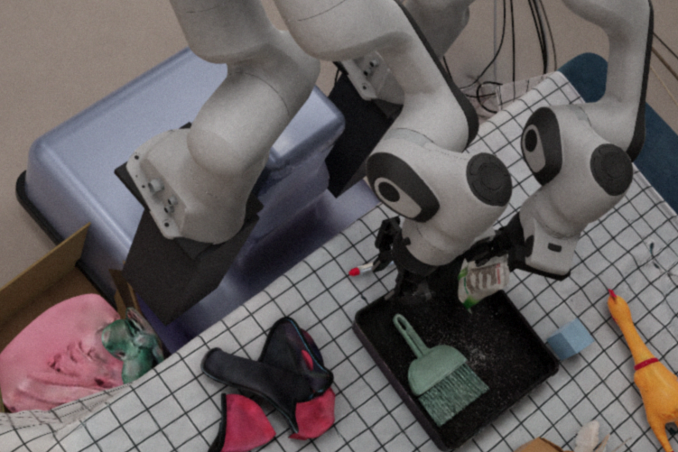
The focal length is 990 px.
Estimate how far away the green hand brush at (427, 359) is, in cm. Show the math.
True span ≈ 19.5 cm
Edge pixels: (394, 316), (464, 408)
Span in the image = sqrt((464 - 394)^2 + (408 - 316)^2) = 116 px
Distance from the camera = focal length * true span / span in the image = 990 * 19.5 / 116 = 166.4 cm
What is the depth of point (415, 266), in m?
1.369
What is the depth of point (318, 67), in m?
1.419
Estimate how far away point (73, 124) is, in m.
2.077
